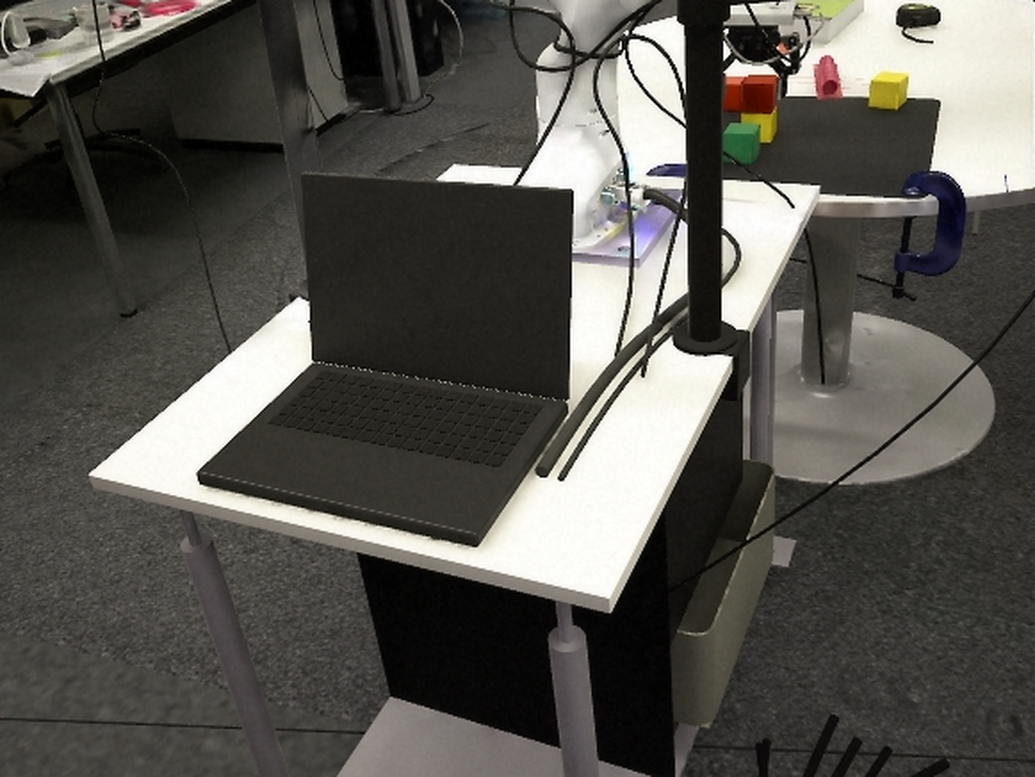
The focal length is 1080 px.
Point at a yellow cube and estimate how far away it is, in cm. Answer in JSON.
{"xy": [889, 95], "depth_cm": 185.9}
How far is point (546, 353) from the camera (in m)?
1.150
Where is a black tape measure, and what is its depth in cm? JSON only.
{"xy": [909, 16], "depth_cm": 223.9}
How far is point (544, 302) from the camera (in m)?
1.133
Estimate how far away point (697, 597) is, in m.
1.732
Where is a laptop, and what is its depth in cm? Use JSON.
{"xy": [440, 474], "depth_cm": 107.5}
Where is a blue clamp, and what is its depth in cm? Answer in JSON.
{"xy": [953, 196], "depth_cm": 154.3}
